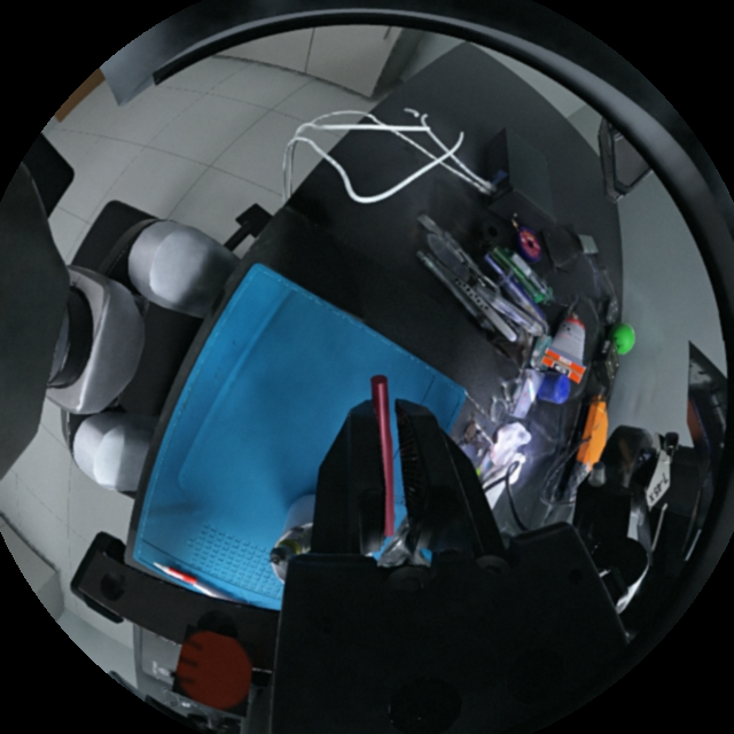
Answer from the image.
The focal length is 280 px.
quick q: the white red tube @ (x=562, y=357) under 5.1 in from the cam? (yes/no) no
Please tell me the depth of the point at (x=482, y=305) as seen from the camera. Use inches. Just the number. 11.1
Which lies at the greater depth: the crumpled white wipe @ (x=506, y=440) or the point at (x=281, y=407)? crumpled white wipe @ (x=506, y=440)
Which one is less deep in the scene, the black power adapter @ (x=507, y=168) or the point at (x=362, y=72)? black power adapter @ (x=507, y=168)
